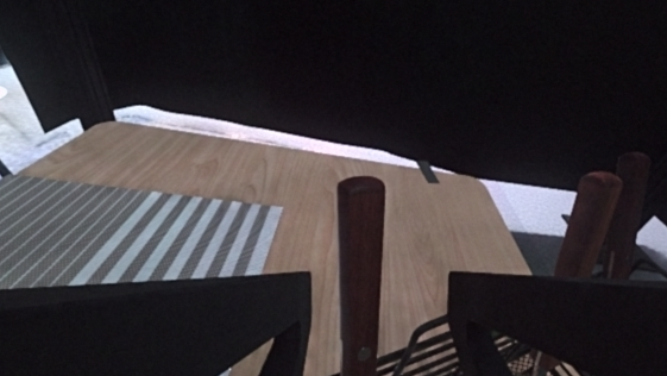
<question>Based on this photo, what's the distance between the wooden handled utensil at (585, 233) and point (29, 248) in mm?</question>
<answer>420 mm.</answer>
<question>How much farther away does point (430, 41) sit than the wooden handled utensil at (585, 233) in mm?</question>
<answer>957 mm.</answer>
<question>the depth at point (574, 41) in mm?</question>
<answer>930 mm.</answer>
